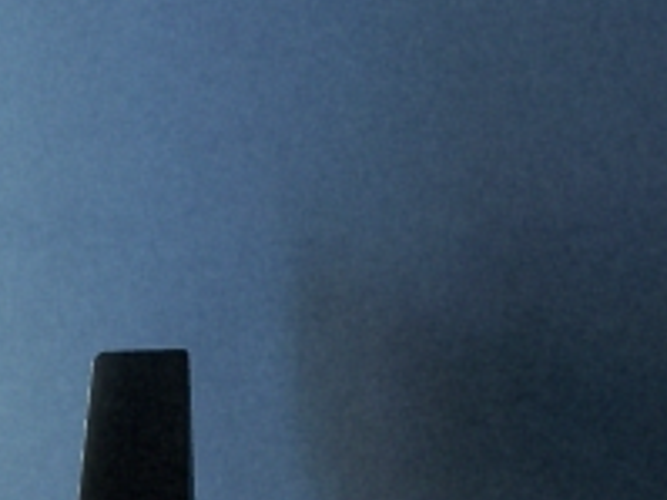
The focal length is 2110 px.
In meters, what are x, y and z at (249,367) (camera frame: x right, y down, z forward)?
(-0.007, 0.010, 0.178)

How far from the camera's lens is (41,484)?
23.4 centimetres

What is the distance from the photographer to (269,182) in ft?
0.552

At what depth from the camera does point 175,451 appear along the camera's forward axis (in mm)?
140

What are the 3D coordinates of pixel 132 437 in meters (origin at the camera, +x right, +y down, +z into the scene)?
(-0.014, 0.013, 0.142)

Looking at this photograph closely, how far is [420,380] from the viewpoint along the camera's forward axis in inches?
5.98

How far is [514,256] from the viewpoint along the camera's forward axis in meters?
0.138

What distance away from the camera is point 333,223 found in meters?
0.160

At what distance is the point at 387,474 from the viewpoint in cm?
15.9

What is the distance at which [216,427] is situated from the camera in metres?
0.187

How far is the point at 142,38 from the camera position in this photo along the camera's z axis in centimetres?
18.6

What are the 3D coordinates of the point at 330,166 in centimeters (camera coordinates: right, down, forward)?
(0.0, -0.6, 15.8)
